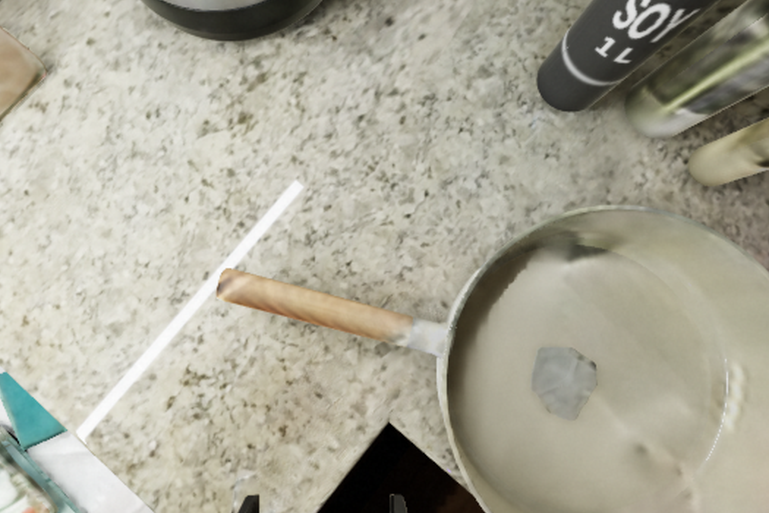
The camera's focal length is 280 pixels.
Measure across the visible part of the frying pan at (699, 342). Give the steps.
Actual size ≈ 26.7 cm
Opposite edges: (455, 461), (663, 209)
Size in pixels = √((663 − 455)² + (461 − 209)²) = 327 px
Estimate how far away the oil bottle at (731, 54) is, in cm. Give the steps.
Actual size ≈ 6.1 cm
Opposite edges: (711, 27), (758, 90)
Size in pixels = √((758 − 711)² + (90 − 27)²) = 79 px
Depth = focal length × actual size / size in pixels = 280 × 6.1 / 79 = 21.6 cm
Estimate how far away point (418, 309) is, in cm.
27.6
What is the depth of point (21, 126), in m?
0.29
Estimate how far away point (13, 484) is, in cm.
38.8
